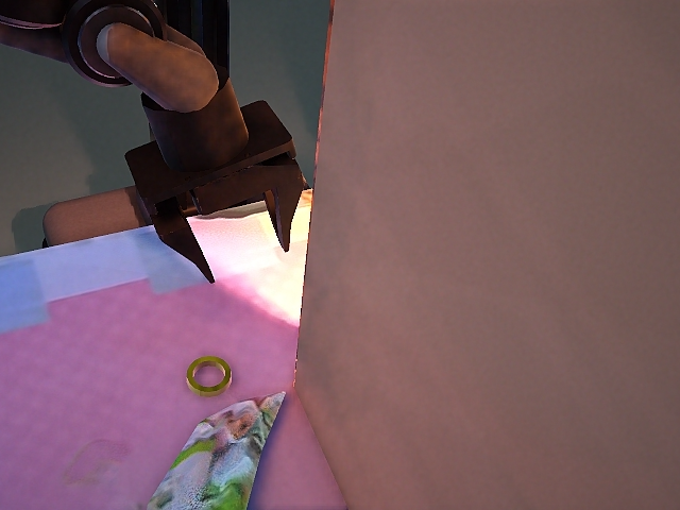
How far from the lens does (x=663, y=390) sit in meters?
0.264

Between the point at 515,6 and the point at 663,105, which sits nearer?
the point at 663,105

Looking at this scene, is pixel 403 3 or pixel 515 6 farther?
pixel 403 3

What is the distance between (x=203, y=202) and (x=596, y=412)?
32.2cm

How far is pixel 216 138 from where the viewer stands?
543 millimetres

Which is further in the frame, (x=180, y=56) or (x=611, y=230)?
(x=180, y=56)

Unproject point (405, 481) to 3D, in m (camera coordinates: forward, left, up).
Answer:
(0.488, -0.036, -0.125)

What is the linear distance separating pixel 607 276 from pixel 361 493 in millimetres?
334

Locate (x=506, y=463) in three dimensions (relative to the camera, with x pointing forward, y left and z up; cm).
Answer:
(37.0, -6.9, -8.7)

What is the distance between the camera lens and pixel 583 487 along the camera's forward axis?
31.7cm

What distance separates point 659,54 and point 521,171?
81 mm

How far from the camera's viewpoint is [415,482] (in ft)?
1.553

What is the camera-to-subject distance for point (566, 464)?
32.5cm

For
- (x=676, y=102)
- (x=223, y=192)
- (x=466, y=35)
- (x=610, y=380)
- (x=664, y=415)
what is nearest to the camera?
(x=676, y=102)

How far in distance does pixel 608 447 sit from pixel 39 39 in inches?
14.37

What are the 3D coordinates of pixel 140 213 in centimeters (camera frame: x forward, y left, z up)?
(152.1, 34.2, 7.2)

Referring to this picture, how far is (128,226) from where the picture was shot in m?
1.496

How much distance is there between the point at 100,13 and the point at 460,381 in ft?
0.895

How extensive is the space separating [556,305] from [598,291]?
26mm

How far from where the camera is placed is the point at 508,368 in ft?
1.147

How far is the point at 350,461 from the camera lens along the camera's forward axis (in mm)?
577

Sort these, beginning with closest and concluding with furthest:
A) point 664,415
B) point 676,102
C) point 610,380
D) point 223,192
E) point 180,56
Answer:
point 676,102, point 664,415, point 610,380, point 180,56, point 223,192

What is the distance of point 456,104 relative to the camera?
342mm
